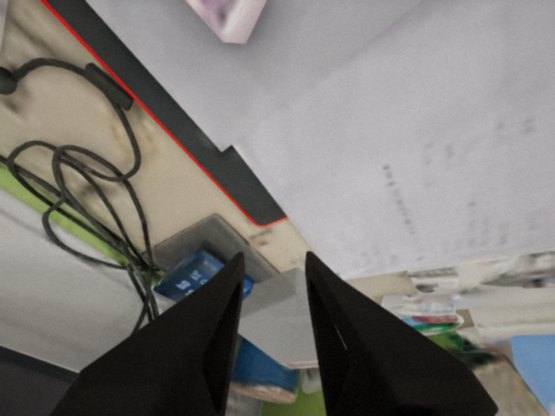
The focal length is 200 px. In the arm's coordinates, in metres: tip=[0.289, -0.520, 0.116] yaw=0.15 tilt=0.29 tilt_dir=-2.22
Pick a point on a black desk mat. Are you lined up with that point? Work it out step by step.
Black desk mat: at (260, 204)
Where the gripper would land: (293, 184)
Gap right in the image ≈ -0.033 m
Gap up in the image ≈ -0.029 m
Image right, in the arm's axes = (cos(yaw), sin(yaw)) = (cos(0.15), sin(0.15)) = (0.989, 0.149)
Image up, in the arm's axes = (-sin(yaw), cos(yaw)) = (-0.149, 0.989)
Move = gap right * image right + gap up * image up = -0.033 * (0.989, 0.149) + (-0.029) * (-0.149, 0.989) = (-0.028, -0.034) m
New position = tip + move = (0.289, -0.520) + (-0.028, -0.034) = (0.261, -0.554) m
Length of the move = sqrt((-0.028)^2 + (-0.034)^2) = 0.044 m
Lined up (within 0.02 m)? 0.044 >= 0.02, so no
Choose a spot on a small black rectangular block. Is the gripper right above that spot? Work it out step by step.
Small black rectangular block: at (92, 76)
Where the gripper would land: (293, 184)
Gap right in the image ≈ -0.156 m
Gap up in the image ≈ 0.076 m
Image right, in the arm's axes = (cos(yaw), sin(yaw)) = (cos(0.15), sin(0.15)) = (0.989, 0.149)
Image up, in the arm's axes = (-sin(yaw), cos(yaw)) = (-0.149, 0.989)
Move = gap right * image right + gap up * image up = -0.156 * (0.989, 0.149) + 0.076 * (-0.149, 0.989) = (-0.166, 0.052) m
New position = tip + move = (0.289, -0.520) + (-0.166, 0.052) = (0.123, -0.468) m
Length of the move = sqrt((-0.166)^2 + 0.052^2) = 0.174 m
Lined up (within 0.02 m)? 0.174 >= 0.02, so no
